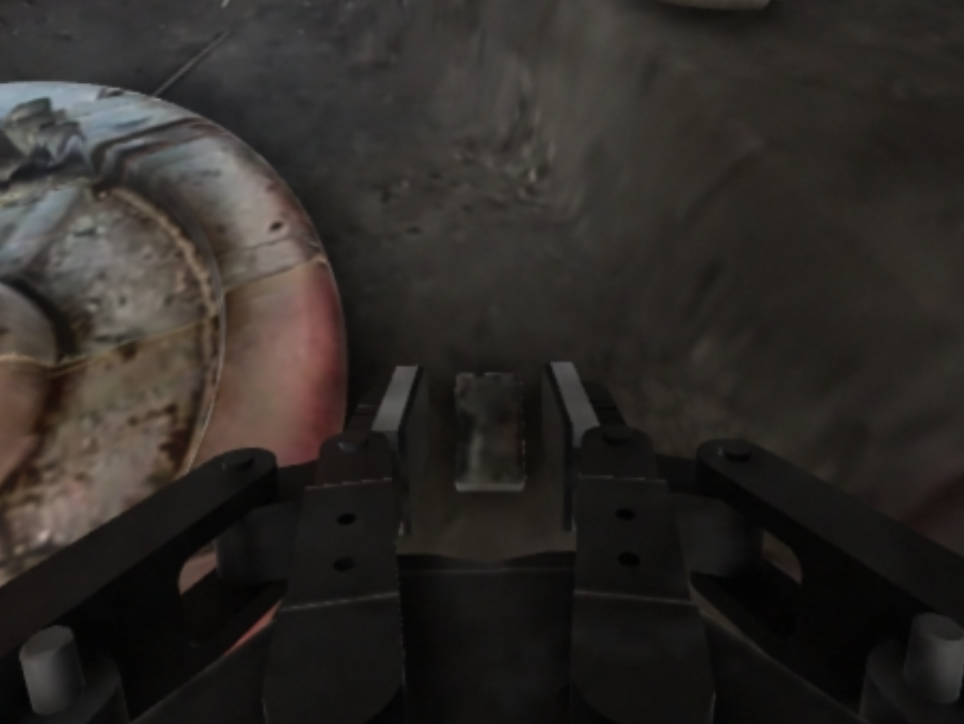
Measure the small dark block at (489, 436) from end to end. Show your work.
True span ≈ 3.0 cm
Opposite edges: (489, 373), (489, 489)
Span in the image = 489 − 373 = 116 px
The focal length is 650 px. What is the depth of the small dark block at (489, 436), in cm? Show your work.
Distance from the camera = focal length × true span / span in the image = 650 × 3.0 / 116 = 16.8 cm
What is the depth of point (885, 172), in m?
0.140
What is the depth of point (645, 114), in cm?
16.7
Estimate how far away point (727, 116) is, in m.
0.149
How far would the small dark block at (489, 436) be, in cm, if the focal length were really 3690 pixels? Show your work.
Distance from the camera = focal length × true span / span in the image = 3690 × 3.0 / 116 = 95.4 cm
